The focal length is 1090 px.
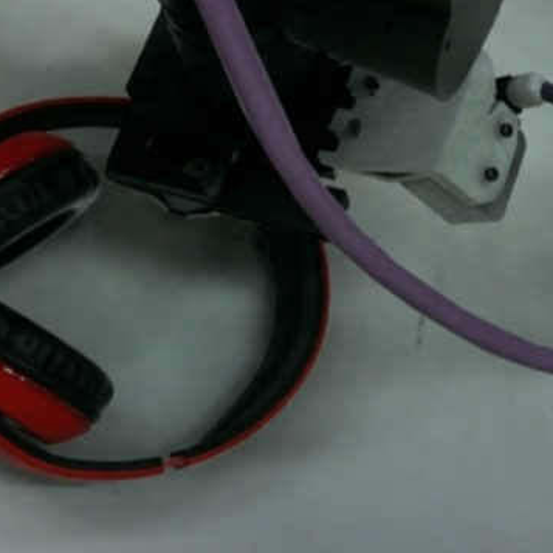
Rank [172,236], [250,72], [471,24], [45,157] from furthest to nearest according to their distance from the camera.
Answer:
[172,236] > [45,157] > [471,24] > [250,72]

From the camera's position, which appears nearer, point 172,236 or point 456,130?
point 456,130

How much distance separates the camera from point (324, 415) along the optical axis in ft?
1.78

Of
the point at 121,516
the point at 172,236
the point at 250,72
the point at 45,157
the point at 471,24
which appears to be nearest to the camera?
the point at 250,72

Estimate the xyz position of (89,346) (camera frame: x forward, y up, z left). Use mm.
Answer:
(530, -33, 90)

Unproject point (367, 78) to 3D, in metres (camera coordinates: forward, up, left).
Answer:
(0.426, 0.078, -0.036)

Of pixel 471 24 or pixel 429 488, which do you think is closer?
pixel 471 24

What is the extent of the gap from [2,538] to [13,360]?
0.11 meters

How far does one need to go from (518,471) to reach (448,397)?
5.1 cm

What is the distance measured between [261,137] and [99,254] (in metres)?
0.32

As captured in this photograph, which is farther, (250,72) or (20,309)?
(20,309)

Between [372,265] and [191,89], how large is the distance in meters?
0.22

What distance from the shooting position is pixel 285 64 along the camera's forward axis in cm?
40.0

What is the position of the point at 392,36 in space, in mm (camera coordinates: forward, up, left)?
(322, 71, -34)

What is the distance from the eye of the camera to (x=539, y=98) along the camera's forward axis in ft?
1.34

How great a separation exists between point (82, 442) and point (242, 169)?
0.530ft

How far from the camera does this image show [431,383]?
55.7 cm

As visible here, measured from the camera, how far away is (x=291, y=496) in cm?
53.2

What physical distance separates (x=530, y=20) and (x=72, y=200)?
0.29 metres

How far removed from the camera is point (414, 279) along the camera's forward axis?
0.789ft

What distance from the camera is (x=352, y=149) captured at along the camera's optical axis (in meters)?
0.42

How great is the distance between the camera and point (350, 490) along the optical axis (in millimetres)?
537

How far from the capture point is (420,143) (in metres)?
0.40
